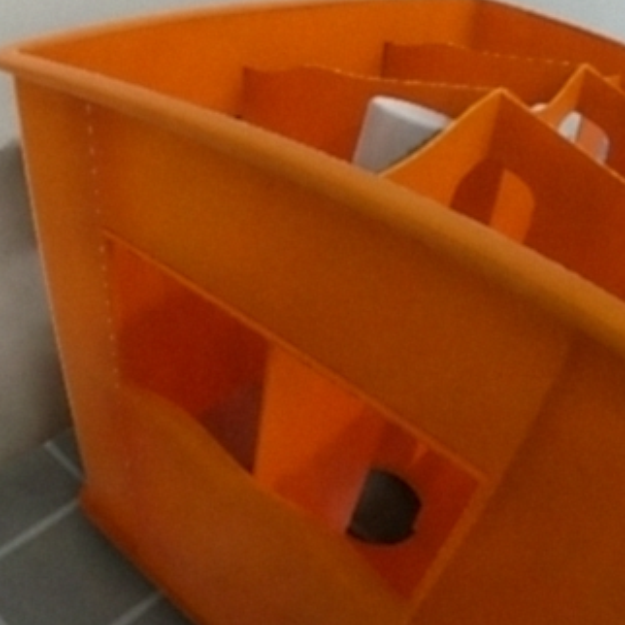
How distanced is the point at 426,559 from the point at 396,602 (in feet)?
0.287

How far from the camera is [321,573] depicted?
97 mm

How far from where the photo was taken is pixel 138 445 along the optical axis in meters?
0.123

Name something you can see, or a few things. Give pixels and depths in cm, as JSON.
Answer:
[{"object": "orange cutlery holder", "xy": [171, 286], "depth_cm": 16.1}]

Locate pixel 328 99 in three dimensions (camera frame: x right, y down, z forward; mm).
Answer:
(5, -47, 135)

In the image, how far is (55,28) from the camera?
140mm

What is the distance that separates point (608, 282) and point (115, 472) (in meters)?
0.117

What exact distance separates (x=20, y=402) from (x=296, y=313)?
148 mm

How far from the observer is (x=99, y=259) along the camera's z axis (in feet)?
0.339

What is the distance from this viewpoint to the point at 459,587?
0.078 m

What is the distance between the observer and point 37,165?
0.337 ft

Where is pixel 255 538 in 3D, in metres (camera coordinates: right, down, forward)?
(-0.009, 0.040, 0.107)

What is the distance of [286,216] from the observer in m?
0.070

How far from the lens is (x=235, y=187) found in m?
0.073
